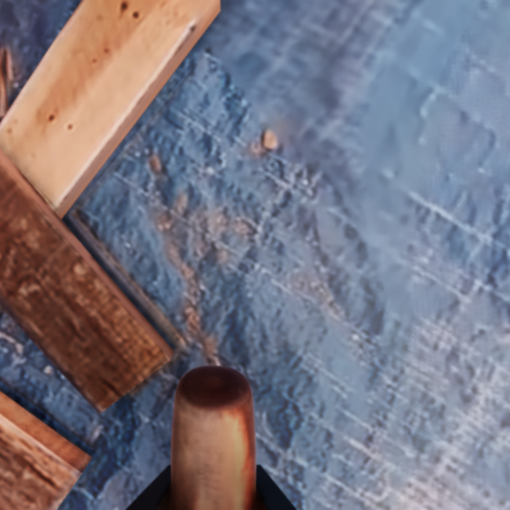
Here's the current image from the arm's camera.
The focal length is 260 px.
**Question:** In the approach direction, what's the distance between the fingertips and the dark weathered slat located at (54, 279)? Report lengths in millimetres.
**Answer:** 21 millimetres from the fingertips.

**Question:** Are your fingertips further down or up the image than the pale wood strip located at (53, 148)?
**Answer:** The fingertips are further down in the image.

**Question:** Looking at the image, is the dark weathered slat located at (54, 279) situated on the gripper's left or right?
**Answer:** Confirmed: left.

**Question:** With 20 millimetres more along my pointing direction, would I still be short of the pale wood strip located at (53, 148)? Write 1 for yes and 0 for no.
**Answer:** 1

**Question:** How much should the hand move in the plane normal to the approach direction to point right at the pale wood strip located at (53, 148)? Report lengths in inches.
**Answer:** Go 3.5 inches left and 6.0 inches up.

